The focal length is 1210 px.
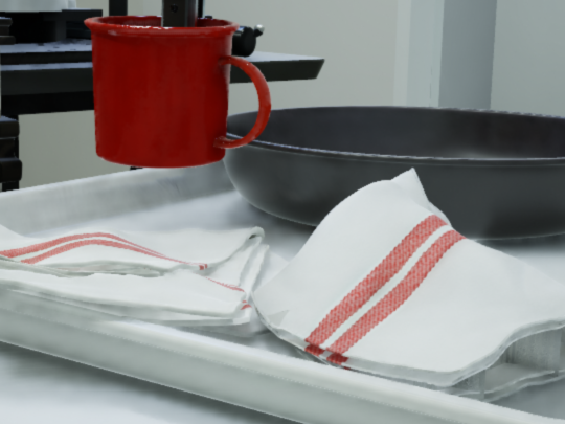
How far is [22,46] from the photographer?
1051mm

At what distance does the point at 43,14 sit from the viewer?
1098mm

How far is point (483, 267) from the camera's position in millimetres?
484

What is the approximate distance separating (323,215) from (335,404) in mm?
330

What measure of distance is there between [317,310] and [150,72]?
230 millimetres

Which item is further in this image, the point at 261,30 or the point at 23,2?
the point at 261,30

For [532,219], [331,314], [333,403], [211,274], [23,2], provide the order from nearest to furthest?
[333,403] < [331,314] < [211,274] < [532,219] < [23,2]

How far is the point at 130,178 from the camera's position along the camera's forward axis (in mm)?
821

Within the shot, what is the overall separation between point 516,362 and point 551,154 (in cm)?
48.2

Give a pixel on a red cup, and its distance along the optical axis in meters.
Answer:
(175, 90), 0.684 meters

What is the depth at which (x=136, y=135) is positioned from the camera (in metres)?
0.690

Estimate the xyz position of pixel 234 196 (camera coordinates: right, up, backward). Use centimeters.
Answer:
(-3.5, 1.1, -88.3)

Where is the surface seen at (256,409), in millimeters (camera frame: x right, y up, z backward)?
(-10, -75, -462)

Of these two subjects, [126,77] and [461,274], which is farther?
[126,77]

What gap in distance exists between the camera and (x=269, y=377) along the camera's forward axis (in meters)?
0.445

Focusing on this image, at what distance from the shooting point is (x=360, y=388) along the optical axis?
0.409 m

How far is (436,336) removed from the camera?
0.455 metres

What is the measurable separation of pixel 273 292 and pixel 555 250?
0.837 feet
